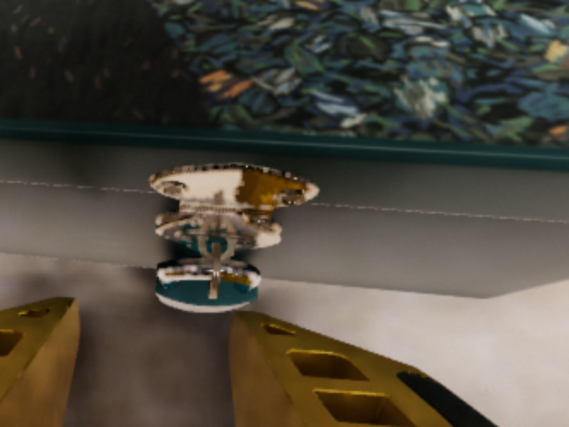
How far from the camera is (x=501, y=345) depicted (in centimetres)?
13.1

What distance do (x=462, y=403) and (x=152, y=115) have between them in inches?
2.30

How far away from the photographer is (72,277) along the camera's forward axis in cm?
10.4

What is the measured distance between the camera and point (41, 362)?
0.190 feet

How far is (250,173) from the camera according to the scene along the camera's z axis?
52 millimetres

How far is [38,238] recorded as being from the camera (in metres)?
0.09

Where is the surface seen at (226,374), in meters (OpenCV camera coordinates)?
(-0.018, 0.043, 0.107)

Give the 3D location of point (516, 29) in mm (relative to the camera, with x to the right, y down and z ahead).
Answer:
(24, -22, 62)

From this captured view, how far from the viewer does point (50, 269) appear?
0.10 metres

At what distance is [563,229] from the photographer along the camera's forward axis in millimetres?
82

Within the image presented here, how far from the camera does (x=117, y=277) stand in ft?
0.35

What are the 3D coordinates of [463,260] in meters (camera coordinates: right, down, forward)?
(0.030, 0.009, 0.098)

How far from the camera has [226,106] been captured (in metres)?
0.05
